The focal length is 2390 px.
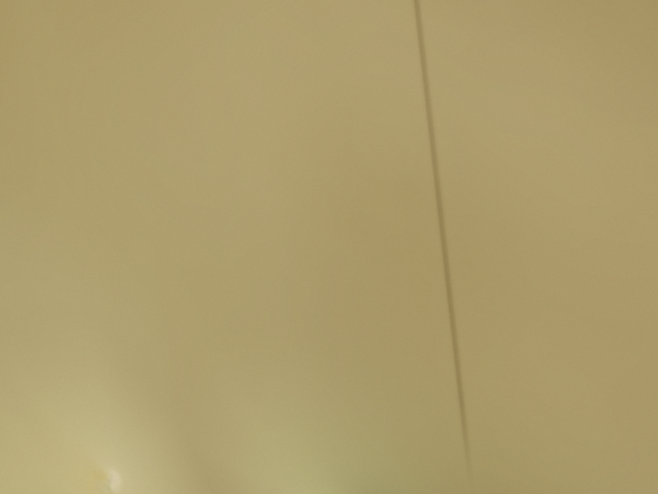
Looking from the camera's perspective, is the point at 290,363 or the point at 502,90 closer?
the point at 502,90

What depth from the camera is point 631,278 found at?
0.72 metres

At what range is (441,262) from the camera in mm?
787

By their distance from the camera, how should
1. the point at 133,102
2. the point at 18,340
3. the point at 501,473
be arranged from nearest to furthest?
the point at 501,473 < the point at 133,102 < the point at 18,340

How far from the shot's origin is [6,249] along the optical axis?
0.99 m

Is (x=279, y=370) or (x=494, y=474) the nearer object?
(x=494, y=474)

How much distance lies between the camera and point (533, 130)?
28.58 inches

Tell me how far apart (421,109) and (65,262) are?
24.6 centimetres

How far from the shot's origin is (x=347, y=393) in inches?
33.85

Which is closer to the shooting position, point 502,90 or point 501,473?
point 502,90

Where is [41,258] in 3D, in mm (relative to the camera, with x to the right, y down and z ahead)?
(-117, 5, 970)

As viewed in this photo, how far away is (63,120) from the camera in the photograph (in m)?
0.91

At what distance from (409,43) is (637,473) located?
156 millimetres

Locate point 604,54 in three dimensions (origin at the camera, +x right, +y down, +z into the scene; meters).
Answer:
(0.080, -0.056, 0.689)

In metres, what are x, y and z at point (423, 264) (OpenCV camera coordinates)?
(0.032, 0.006, 0.794)

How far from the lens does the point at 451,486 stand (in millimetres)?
841

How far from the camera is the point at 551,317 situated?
0.76m

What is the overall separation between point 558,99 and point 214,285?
0.713 ft

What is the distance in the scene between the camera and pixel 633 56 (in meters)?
0.68

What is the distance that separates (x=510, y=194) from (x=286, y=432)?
19.0 centimetres

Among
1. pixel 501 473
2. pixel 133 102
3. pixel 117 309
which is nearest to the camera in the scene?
pixel 501 473

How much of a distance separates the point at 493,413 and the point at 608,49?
0.17 meters

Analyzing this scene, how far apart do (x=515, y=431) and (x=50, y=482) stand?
0.32 metres
